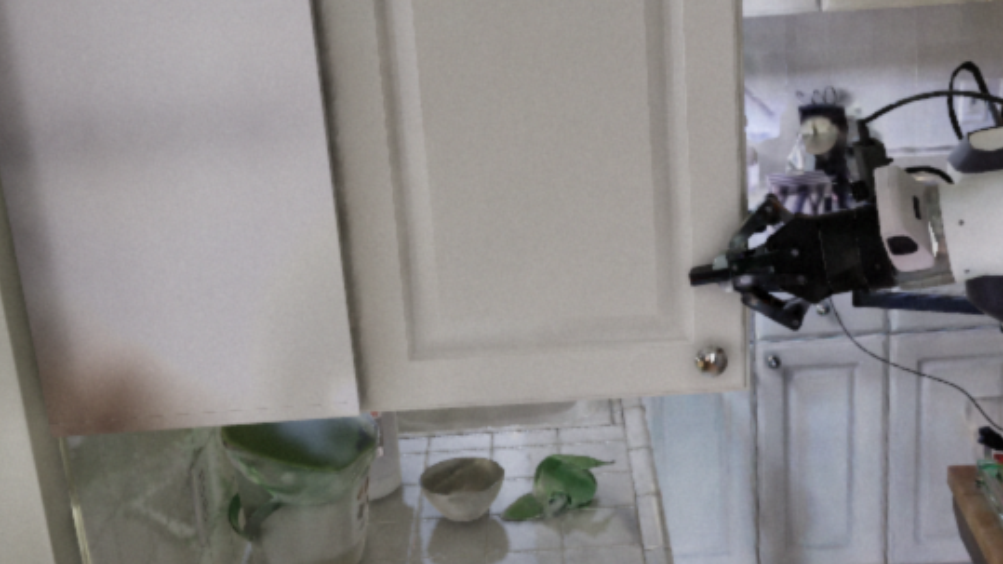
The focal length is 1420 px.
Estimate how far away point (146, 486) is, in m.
1.638
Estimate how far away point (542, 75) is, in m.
1.271
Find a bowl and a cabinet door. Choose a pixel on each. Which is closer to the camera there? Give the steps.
Bowl: at (454, 484), depth ≈ 218.3 cm
Cabinet door: at (808, 356), depth ≈ 322.7 cm
Depths: 218.3 < 322.7
Closer to the camera: bowl
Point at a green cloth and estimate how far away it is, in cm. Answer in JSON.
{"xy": [553, 497], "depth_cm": 213.1}
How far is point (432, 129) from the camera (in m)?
1.289
